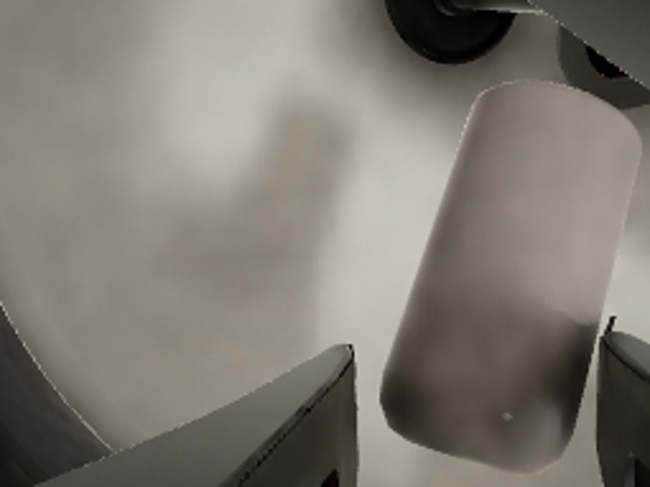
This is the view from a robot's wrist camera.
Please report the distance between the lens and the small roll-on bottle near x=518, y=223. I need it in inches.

Around 3.6 in.

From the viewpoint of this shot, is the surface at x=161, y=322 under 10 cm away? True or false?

false

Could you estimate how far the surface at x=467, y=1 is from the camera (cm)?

Roughly 20.1 cm from the viewpoint.

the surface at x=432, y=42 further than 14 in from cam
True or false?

false

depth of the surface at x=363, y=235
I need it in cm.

The surface at x=363, y=235 sits about 23.1 cm away.

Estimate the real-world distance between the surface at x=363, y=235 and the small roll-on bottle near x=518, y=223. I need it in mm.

Straight line: 140 mm.

